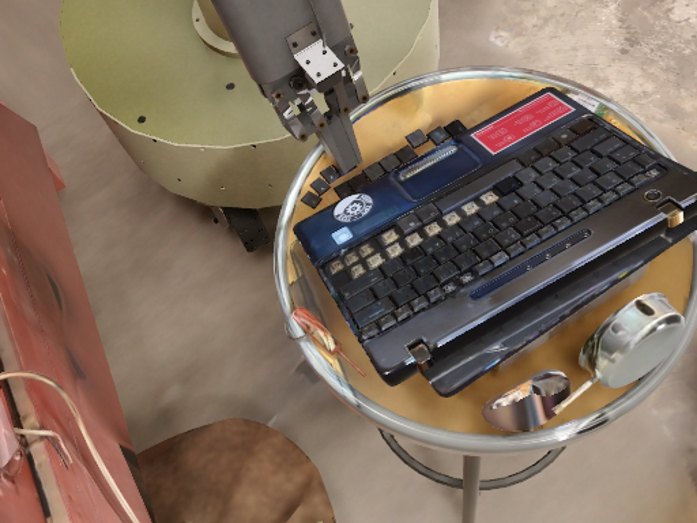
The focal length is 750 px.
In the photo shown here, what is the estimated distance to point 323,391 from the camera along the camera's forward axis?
1.193m

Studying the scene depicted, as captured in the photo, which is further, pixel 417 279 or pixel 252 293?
pixel 252 293

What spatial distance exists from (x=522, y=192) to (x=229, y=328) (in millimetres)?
757

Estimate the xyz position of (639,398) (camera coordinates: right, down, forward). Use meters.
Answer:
(0.229, 0.108, 0.592)

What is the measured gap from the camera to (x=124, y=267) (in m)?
1.344

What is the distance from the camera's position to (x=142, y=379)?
1244 millimetres

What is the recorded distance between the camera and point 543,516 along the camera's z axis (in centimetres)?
106.8

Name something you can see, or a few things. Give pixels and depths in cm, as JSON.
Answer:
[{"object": "black laptop", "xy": [415, 285], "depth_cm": 57.3}, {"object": "power cord", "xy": [83, 428], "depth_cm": 65.5}, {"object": "silver metal cylinder", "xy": [652, 318], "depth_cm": 53.7}]

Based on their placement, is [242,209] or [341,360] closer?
[341,360]

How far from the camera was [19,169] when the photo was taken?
99.0cm

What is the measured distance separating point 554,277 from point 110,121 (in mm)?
745

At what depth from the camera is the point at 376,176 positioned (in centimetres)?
71.7

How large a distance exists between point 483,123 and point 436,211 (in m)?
0.124

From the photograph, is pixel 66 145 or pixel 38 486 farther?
pixel 66 145

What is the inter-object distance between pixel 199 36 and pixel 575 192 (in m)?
0.689

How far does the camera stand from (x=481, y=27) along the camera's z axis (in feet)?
4.847

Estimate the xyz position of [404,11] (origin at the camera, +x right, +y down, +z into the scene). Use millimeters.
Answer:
(80, -352, 1057)

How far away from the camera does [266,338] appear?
124.7 centimetres
